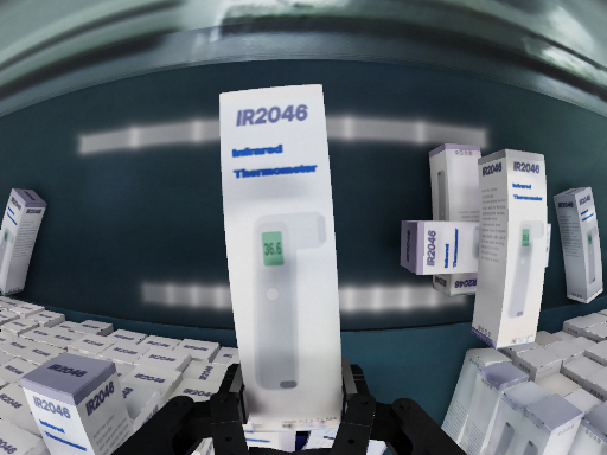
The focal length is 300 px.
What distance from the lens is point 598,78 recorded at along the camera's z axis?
1.090 ft

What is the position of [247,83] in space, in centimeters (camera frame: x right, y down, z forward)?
(-7.1, -18.1, 34.5)

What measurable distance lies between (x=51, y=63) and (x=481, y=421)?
831 mm

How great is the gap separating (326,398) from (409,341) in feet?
0.828

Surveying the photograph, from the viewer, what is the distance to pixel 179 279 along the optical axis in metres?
0.351

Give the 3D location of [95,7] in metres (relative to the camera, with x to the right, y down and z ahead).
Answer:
(-0.359, -0.379, 0.332)

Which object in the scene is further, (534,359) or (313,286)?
(534,359)

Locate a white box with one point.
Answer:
(270, 249)

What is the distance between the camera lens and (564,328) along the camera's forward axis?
33.7cm

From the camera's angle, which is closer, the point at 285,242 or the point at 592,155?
the point at 285,242

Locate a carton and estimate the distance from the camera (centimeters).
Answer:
(480, 416), 26.9 centimeters

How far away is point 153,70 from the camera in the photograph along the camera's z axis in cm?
33.9

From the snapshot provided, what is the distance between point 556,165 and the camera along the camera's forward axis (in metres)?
0.346

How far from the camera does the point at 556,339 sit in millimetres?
302

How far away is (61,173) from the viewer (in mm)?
348

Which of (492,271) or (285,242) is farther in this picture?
(492,271)

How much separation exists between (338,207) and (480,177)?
163 mm

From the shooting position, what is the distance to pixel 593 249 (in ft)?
0.986

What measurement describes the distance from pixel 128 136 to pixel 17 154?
10.46 inches
